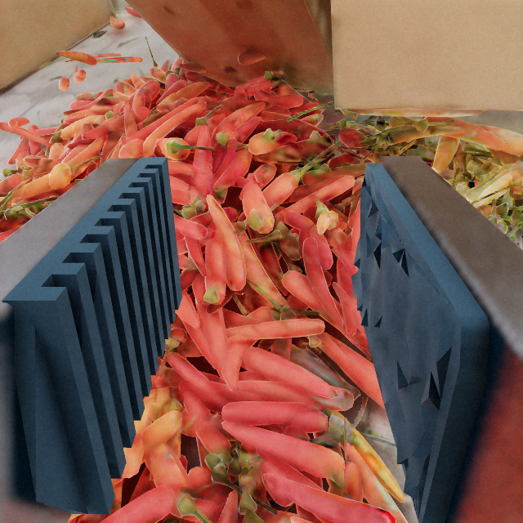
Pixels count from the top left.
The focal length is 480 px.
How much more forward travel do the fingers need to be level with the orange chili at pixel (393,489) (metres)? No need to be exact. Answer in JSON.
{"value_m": 0.06}

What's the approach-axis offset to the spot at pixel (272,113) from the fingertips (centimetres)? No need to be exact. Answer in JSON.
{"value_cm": 25}

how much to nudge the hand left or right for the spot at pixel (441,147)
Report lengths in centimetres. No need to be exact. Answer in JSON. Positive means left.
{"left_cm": -11}

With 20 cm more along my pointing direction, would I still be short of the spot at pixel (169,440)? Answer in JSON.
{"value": false}

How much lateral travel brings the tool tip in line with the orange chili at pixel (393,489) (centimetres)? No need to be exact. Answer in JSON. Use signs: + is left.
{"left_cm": -5}

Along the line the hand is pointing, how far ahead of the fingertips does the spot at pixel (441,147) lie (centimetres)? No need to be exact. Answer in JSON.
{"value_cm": 24}

